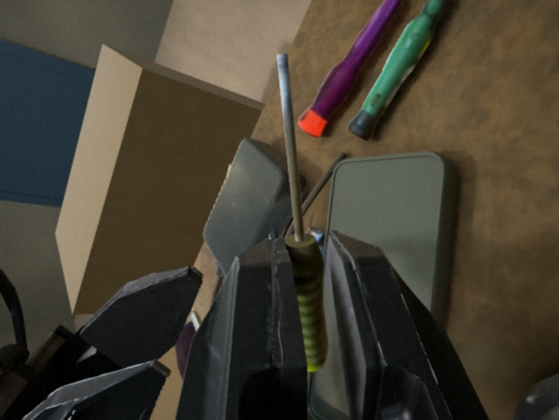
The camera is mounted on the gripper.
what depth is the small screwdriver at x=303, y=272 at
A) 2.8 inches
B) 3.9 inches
B)
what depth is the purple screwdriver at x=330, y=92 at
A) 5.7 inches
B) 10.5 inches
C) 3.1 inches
B)
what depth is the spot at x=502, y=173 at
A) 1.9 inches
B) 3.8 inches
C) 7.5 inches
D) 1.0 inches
C)
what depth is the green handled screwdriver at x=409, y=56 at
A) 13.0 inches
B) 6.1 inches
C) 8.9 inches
C)
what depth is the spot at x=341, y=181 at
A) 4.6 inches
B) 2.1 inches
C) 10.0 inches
C)
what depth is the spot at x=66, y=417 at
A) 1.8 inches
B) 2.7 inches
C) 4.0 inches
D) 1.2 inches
C)
